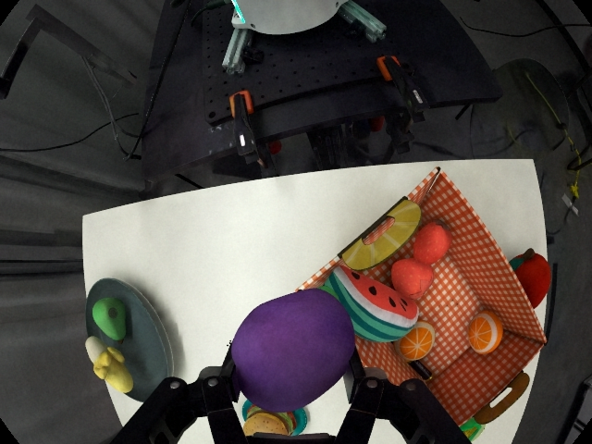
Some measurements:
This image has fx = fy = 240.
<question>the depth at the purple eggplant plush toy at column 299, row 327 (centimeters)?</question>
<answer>Around 11 cm.</answer>
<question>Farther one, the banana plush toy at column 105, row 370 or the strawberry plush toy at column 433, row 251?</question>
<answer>The banana plush toy.</answer>
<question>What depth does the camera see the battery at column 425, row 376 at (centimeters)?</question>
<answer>Around 25 cm.</answer>
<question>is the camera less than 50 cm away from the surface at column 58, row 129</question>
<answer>No.</answer>
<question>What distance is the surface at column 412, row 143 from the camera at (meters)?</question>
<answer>Around 1.04 m.</answer>
